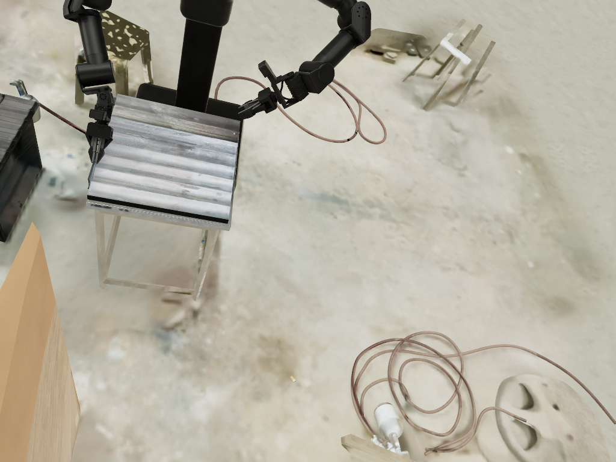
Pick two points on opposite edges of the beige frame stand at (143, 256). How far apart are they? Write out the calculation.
True size ~ 44.0 cm
Edges: (96, 249), (208, 266)
Size in the image = sqrt((208 - 96)**2 + (266 - 249)**2) = 113 px
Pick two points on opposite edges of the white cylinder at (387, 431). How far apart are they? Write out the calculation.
True size ~ 13.7 cm
Edges: (373, 435), (403, 428)
Size in the image = sqrt((403 - 373)**2 + (435 - 428)**2) = 31 px
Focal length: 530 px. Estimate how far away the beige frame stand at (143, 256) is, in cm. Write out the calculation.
Distance = focal length * true size / size in the image = 530 * 44.0 / 113 = 206.4 cm
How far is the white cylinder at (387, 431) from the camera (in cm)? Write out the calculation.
Distance = focal length * true size / size in the image = 530 * 13.7 / 31 = 234.2 cm
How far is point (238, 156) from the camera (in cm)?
276.3
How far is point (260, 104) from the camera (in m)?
1.862
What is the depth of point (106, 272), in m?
2.390
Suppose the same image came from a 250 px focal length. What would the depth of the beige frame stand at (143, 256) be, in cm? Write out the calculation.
Distance = focal length * true size / size in the image = 250 * 44.0 / 113 = 97.3 cm
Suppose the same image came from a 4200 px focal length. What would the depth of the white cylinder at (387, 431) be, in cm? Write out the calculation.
Distance = focal length * true size / size in the image = 4200 * 13.7 / 31 = 1856.1 cm
